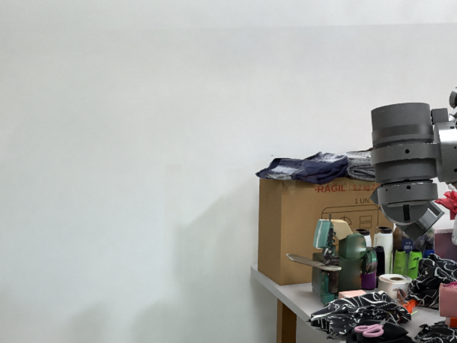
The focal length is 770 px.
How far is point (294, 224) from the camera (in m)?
2.417
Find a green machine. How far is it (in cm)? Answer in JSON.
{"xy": [330, 262], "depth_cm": 225.1}
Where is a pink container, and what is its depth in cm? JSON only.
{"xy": [452, 306], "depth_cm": 200.4}
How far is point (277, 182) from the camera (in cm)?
240.3
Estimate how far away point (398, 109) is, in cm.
136.6
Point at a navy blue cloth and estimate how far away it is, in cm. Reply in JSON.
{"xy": [327, 166], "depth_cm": 242.2}
